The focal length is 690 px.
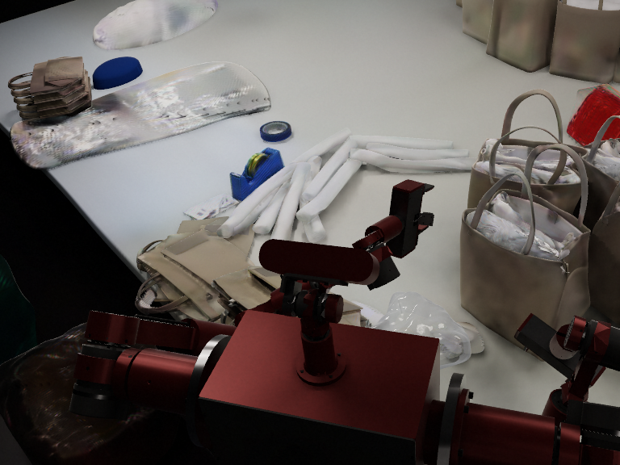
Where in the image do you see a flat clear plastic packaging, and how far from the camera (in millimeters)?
(131, 116), 2993 millimeters

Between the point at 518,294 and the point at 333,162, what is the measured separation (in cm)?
96.4

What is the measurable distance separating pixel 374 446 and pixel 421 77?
2.370m

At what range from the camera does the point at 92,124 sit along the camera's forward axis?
9.747 ft

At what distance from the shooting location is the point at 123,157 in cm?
274.8

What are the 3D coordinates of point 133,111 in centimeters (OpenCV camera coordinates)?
(-76.9, -52.6, 302.8)

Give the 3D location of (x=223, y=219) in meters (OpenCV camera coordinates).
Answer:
(-0.283, -0.041, 2.269)

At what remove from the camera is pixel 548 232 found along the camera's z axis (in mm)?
1710

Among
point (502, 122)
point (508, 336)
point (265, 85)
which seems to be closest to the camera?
point (508, 336)

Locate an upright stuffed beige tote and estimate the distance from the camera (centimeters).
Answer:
(539,242), 155.4 centimeters

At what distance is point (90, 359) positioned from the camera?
3.674ft

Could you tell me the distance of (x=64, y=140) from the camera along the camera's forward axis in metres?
2.880

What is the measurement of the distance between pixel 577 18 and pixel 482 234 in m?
1.548

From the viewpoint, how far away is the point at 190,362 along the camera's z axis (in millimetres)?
1088

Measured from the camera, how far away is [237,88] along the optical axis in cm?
312.1

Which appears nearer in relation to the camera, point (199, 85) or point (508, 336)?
point (508, 336)

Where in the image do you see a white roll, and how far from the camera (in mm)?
(444,164), 2388 mm

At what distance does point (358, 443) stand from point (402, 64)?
2.510m

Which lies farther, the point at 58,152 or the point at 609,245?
the point at 58,152

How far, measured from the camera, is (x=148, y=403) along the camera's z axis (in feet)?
3.588
